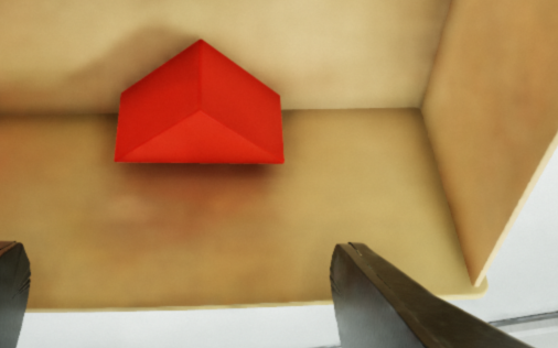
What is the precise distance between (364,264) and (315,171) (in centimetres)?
7.4

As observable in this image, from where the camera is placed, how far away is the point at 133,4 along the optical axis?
0.177 m

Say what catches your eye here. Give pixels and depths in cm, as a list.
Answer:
- red triangular block (202, 84): 17.9 cm

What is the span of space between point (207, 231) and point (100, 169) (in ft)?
0.128

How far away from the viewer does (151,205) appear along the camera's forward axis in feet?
0.641

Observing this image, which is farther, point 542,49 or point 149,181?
point 149,181

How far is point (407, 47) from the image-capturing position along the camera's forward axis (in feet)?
0.643

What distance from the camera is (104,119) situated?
0.696 ft

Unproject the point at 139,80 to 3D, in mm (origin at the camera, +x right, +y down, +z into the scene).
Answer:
(-41, -28, 200)

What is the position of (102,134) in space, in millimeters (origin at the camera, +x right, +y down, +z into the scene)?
(-55, -12, 209)

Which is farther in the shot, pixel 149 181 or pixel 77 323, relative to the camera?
pixel 77 323

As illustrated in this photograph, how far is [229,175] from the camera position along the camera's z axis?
0.662 feet

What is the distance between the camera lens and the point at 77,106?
0.210m

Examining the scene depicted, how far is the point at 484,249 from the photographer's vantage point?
17.4 centimetres

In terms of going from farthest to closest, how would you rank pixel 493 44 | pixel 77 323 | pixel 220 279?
pixel 77 323 → pixel 220 279 → pixel 493 44

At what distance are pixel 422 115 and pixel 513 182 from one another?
6.8 cm

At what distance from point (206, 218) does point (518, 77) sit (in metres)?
0.092

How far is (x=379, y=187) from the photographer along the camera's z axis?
20.2 centimetres
